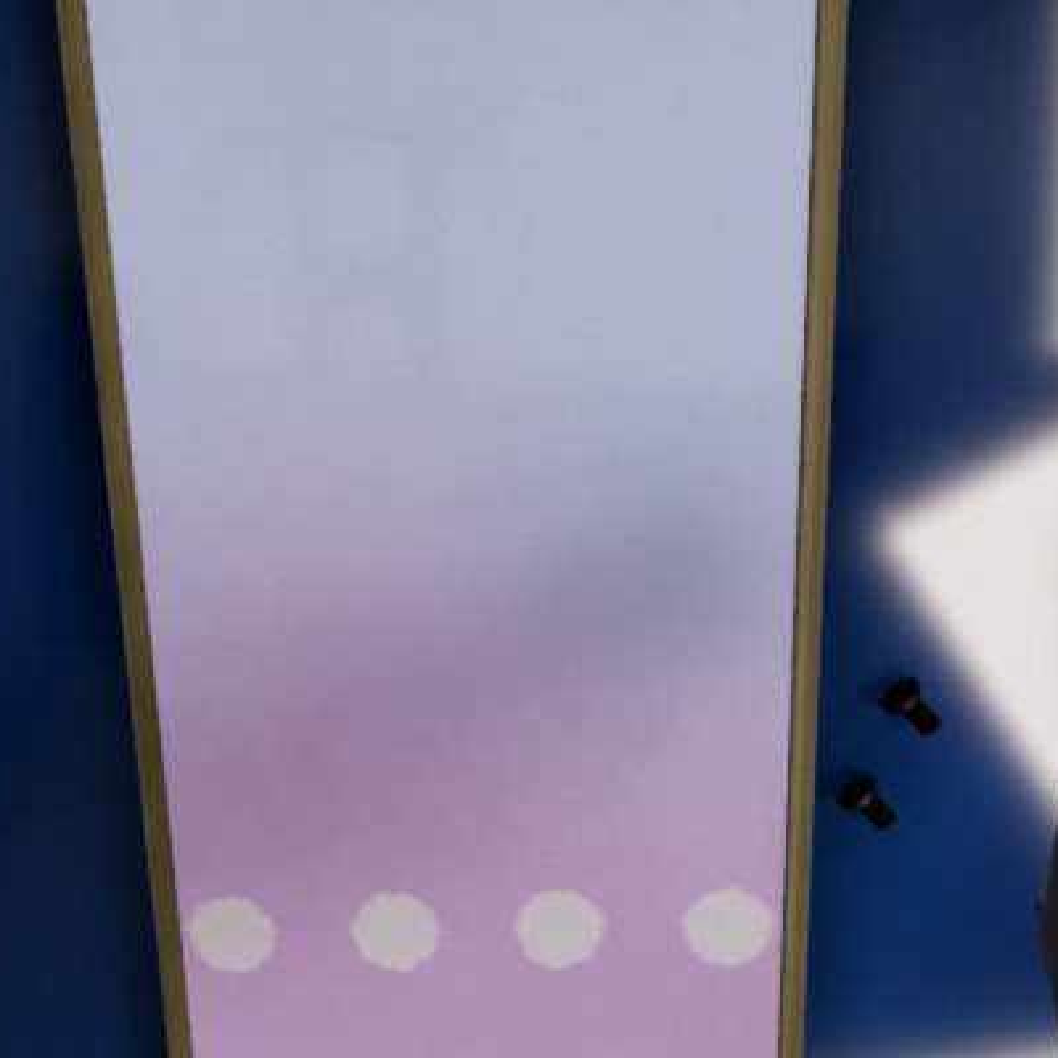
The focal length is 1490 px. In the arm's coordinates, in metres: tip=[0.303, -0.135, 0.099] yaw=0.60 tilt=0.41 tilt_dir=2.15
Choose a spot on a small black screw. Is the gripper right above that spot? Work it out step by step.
Small black screw: pixel (927, 726)
Spot straight below the gripper: (433, 504)
Offset right in the picture: about 0.054 m
Offset up in the picture: about -0.029 m
Picture right, in the arm's axes = (cos(yaw), sin(yaw)) = (cos(0.60), sin(0.60)) = (0.825, 0.565)
Picture up, in the arm's axes = (-sin(yaw), cos(yaw)) = (-0.565, 0.825)
Move = offset right * picture right + offset up * picture up = 0.054 * (0.825, 0.565) + (-0.029) * (-0.565, 0.825) = (0.061, 0.007) m
New position = tip + move = (0.303, -0.135) + (0.061, 0.007) = (0.364, -0.128) m
Length of the move = sqrt(0.061^2 + 0.007^2) = 0.061 m
Lined up (within 0.02 m)? 0.061 >= 0.02, so no
